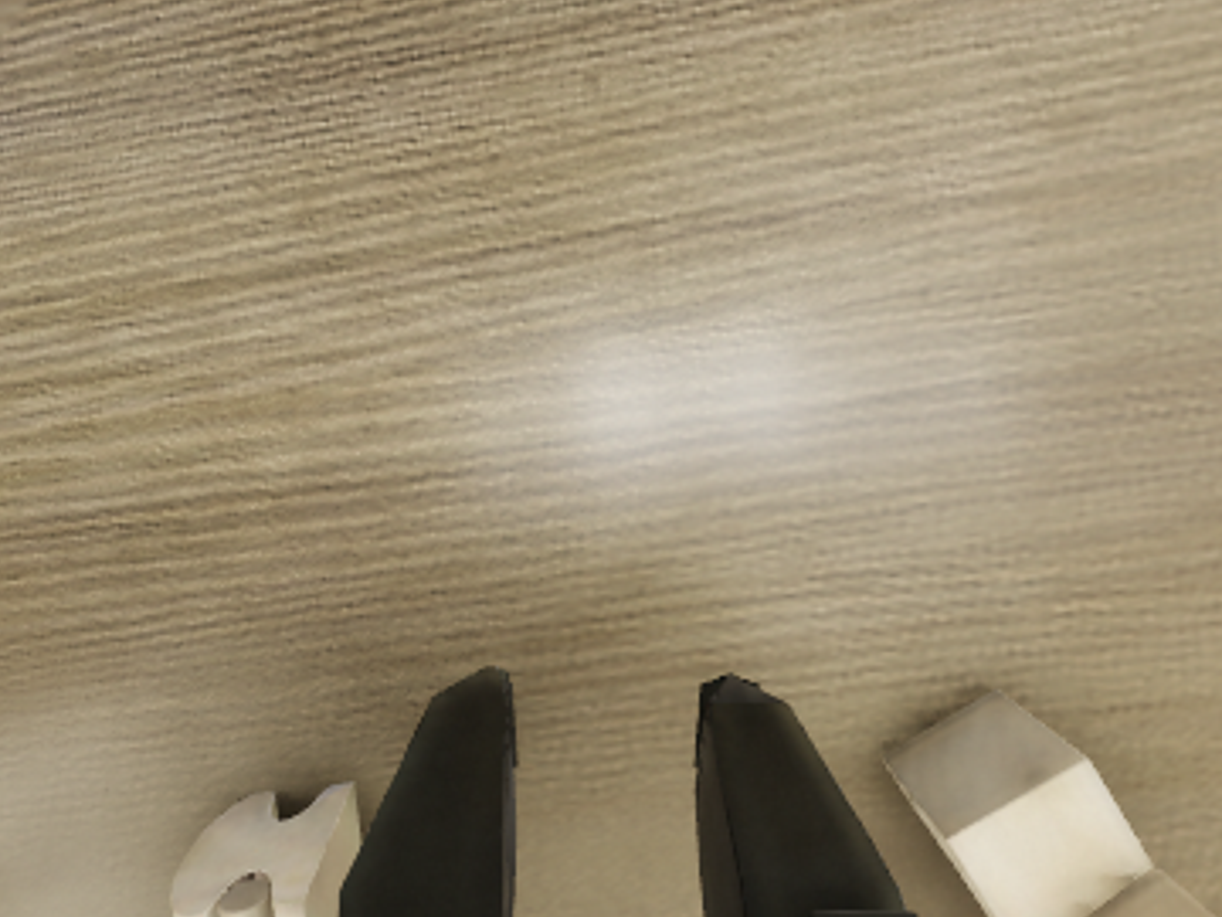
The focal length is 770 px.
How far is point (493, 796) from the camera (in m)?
0.090
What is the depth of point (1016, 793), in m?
0.140
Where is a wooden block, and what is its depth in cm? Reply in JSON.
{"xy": [1033, 860], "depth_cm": 14.0}
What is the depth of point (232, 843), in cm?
15.7
